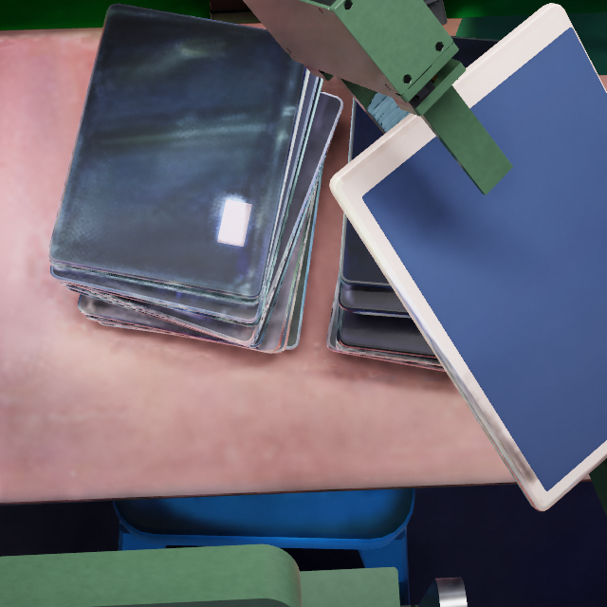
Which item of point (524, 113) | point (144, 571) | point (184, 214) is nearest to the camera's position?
point (144, 571)

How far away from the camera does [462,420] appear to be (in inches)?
57.82

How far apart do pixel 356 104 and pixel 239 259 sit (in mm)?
168

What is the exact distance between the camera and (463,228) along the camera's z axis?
42.02 inches

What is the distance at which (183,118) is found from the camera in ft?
4.693

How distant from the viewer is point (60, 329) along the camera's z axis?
4.873 feet

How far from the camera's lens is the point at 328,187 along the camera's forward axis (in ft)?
5.021

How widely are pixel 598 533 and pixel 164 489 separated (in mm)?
845

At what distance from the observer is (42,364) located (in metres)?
1.476

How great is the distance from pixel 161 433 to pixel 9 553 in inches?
28.18

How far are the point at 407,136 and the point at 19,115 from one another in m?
0.606

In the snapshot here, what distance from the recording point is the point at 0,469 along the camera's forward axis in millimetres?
1447

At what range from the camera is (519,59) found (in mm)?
1050

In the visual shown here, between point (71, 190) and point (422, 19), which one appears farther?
point (71, 190)

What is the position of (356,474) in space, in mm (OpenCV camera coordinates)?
(44, 144, 1453)

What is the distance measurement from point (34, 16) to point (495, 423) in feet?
2.250

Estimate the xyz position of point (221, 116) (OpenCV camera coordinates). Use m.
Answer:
(-0.068, -0.155, 1.432)

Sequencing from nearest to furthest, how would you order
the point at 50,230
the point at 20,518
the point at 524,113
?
1. the point at 524,113
2. the point at 50,230
3. the point at 20,518

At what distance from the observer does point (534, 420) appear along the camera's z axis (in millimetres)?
1135

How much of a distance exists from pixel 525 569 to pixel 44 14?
0.940 m

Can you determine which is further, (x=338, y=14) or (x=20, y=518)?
(x=20, y=518)

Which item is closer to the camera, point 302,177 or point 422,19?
point 422,19

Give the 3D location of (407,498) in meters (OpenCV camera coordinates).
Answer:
(0.102, 0.191, 1.693)
